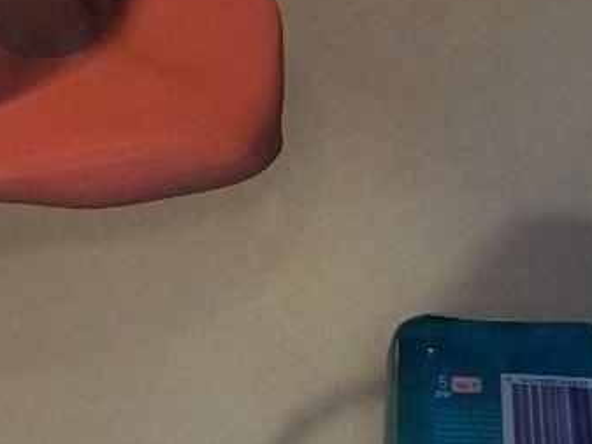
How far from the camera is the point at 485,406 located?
0.185 m

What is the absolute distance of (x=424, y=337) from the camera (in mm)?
196

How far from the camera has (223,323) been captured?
0.245m

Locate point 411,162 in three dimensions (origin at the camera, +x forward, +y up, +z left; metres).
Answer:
(0.275, 0.020, -0.039)

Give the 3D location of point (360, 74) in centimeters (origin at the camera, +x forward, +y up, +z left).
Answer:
(29.7, 5.2, -2.4)

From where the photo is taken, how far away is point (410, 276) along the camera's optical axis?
25.1 cm

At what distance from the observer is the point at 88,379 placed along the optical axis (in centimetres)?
23.6

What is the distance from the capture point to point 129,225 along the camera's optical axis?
0.872ft

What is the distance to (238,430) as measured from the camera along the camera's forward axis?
226 mm

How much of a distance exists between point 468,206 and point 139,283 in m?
0.108

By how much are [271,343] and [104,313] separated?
52mm

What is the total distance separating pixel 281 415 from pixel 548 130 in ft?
0.445

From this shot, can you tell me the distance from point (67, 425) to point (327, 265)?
9.0 cm

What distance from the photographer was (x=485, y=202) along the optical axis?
10.42 inches

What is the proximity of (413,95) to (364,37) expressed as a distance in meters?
0.032

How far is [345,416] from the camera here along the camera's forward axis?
8.91 inches

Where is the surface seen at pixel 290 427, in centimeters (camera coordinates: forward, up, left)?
(22.5, -5.8, 0.1)
